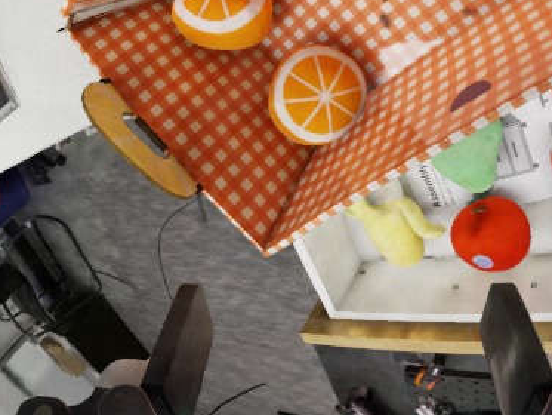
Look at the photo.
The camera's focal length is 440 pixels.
Figure out whether the orange half plush at [241, 12] or the big red apple plush at [480, 240] is nearer the camera.
(a) the orange half plush
(b) the big red apple plush
(a)
Figure out whether the spot at pixel [179, 306] or the spot at pixel [469, 359] is nearer the camera.
(a) the spot at pixel [179, 306]
(b) the spot at pixel [469, 359]
(a)
Figure out whether the spot at pixel [197, 325] or the spot at pixel [523, 252] is nearer the camera.
(a) the spot at pixel [197, 325]
(b) the spot at pixel [523, 252]
(a)
Figure out whether the spot at pixel [521, 151] or the spot at pixel [290, 273] is nearer the camera.
(a) the spot at pixel [521, 151]
(b) the spot at pixel [290, 273]
(a)
What's the depth to the spot at pixel [278, 292]?
(a) 421 centimetres
(b) 91 centimetres
(c) 196 centimetres
(c)
